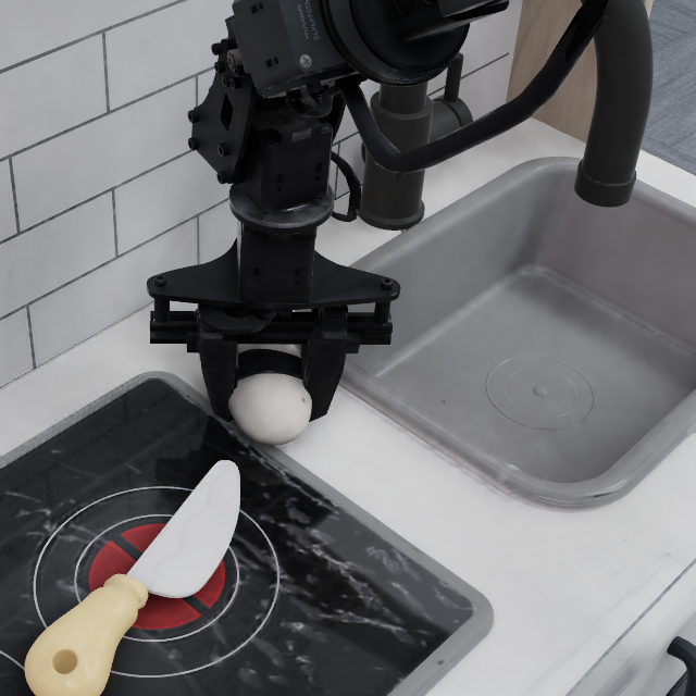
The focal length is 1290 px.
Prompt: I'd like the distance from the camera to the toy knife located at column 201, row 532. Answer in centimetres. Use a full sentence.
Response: By my estimate, the toy knife located at column 201, row 532 is 49.5 cm from the camera.

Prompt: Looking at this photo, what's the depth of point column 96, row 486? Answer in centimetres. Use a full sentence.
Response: From where the picture was taken, point column 96, row 486 is about 51.7 cm away.

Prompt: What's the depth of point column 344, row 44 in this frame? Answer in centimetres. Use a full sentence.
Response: The distance between the lens and point column 344, row 44 is 36.9 cm.

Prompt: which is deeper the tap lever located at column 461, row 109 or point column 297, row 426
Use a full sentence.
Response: Measured from the camera, the farther of the tap lever located at column 461, row 109 and point column 297, row 426 is the tap lever located at column 461, row 109.

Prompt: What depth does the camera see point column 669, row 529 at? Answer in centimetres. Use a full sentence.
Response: The distance from the camera to point column 669, row 529 is 52.7 cm.

